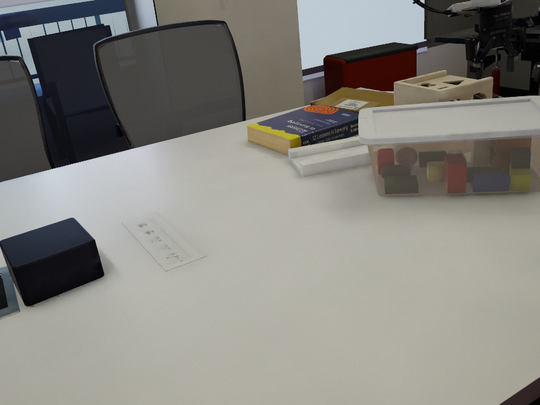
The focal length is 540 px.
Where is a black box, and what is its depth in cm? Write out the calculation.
Position in the image: (54, 264)
Edges: (10, 275), (96, 244)
Size in the image = sqrt((96 - 10)^2 + (275 - 244)^2) = 91 px
Real size: about 12.9 cm
Depth = focal length * real size / size in the image = 540 * 12.9 / 91 = 76.5 cm
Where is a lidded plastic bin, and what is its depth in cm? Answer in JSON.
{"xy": [535, 166], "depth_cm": 89.4}
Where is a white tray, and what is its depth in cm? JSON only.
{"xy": [337, 160], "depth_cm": 111.9}
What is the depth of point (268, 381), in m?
0.590
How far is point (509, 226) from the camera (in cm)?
82.7
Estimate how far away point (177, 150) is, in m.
1.398
